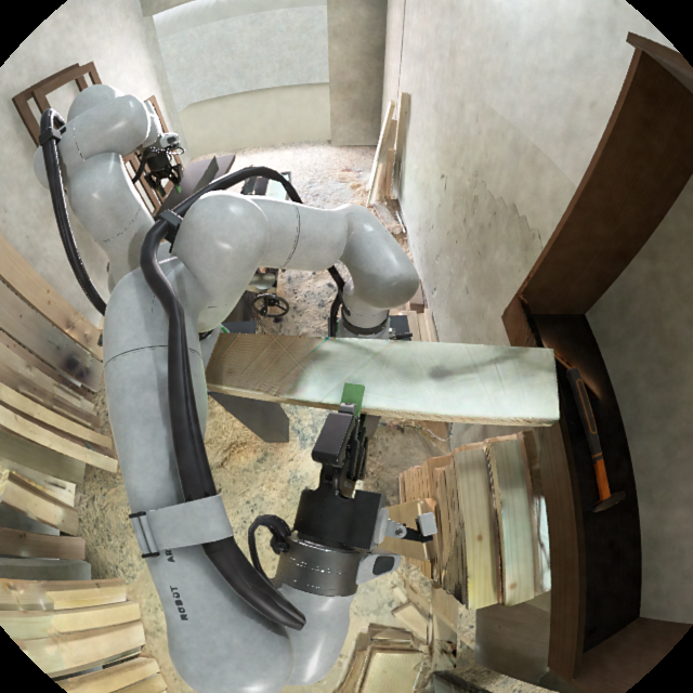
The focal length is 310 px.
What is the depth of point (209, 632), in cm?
11.8
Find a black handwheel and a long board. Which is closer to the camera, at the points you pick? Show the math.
Black handwheel: at (262, 312), depth ≈ 119.5 cm
Long board: at (234, 364), depth ≈ 41.3 cm
Depths: 41.3 < 119.5
Closer: long board
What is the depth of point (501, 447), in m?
0.73
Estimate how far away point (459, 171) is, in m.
1.22
